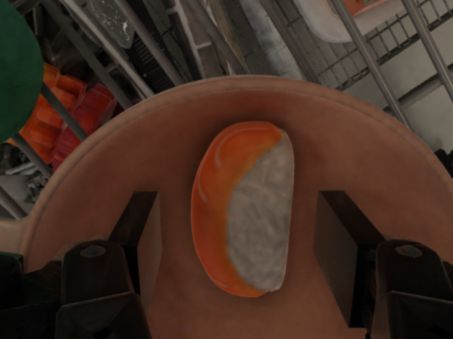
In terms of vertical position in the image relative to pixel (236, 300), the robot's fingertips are further up.
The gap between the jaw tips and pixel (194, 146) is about 32 millimetres.
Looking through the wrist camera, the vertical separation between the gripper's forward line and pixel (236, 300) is 48 millimetres down.
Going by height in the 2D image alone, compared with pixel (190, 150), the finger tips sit lower.
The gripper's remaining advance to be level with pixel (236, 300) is 23 millimetres.
